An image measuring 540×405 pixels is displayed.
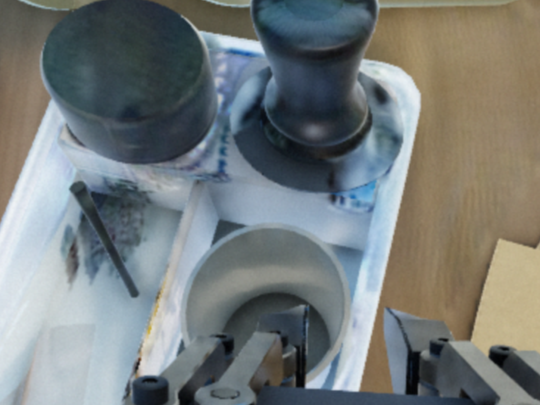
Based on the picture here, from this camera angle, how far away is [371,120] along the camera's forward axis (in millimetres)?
280

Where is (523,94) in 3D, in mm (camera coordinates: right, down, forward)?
(119, -50, 352)

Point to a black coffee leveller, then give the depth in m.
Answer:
(133, 59), 0.271 m

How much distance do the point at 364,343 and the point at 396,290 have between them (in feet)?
0.227

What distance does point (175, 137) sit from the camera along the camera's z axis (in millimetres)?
276

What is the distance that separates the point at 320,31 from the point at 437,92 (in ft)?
0.522

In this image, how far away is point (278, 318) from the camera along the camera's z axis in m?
0.199

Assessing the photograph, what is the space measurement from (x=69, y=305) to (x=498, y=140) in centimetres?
20.9

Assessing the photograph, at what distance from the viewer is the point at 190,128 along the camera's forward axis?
0.277 meters

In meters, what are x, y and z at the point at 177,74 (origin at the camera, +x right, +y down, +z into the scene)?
(-0.034, -0.046, 0.267)

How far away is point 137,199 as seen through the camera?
330 mm

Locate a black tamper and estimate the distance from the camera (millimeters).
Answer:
(350, 142), 275 millimeters

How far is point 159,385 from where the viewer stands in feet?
0.400

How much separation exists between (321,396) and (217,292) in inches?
5.20

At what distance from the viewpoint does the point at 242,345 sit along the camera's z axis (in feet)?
0.970

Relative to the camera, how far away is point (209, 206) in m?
0.307
